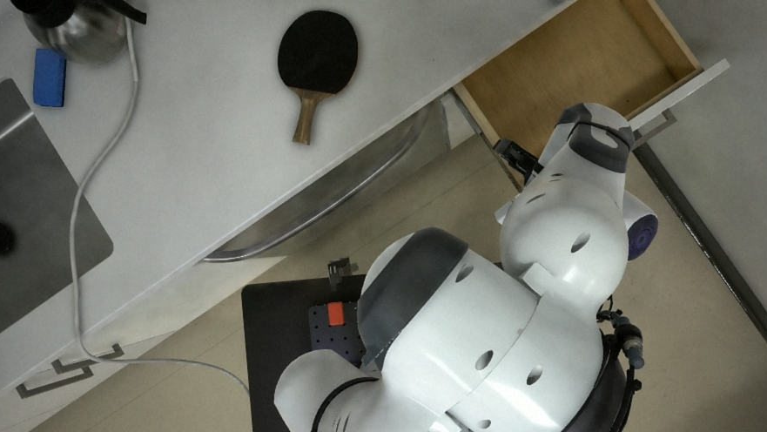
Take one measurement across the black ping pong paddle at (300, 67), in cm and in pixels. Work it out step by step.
Real span ≈ 14.1 cm
Endpoints: (278, 53), (339, 93)
Span in the image = √((339 - 278)² + (93 - 53)²) = 73 px
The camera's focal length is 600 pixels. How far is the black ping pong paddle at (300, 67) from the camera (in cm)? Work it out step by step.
Distance = focal length · real span / span in the image = 600 · 14.1 / 73 = 115.9 cm
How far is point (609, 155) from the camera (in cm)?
57.5
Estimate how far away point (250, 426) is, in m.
2.026
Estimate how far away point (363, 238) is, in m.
1.986
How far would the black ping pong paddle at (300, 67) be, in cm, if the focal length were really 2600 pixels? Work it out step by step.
Distance = focal length · real span / span in the image = 2600 · 14.1 / 73 = 502.2 cm
